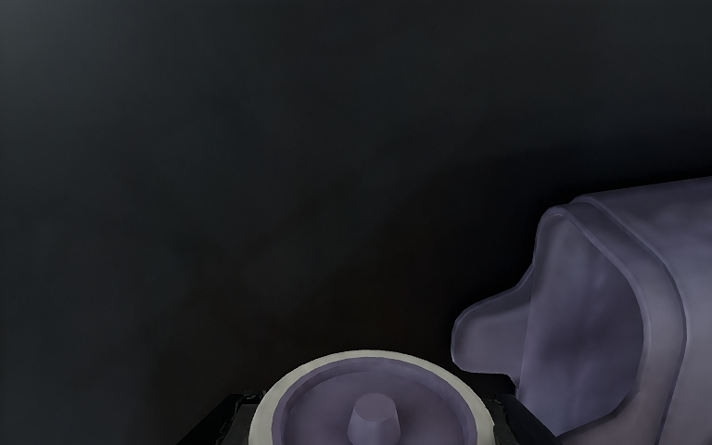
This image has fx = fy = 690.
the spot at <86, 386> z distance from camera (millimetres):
136
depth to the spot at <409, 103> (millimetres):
123
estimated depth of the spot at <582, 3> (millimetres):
121
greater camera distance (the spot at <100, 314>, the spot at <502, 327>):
spot at <502, 327>
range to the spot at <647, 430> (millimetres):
118
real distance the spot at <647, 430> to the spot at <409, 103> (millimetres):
70
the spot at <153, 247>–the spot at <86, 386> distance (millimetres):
34
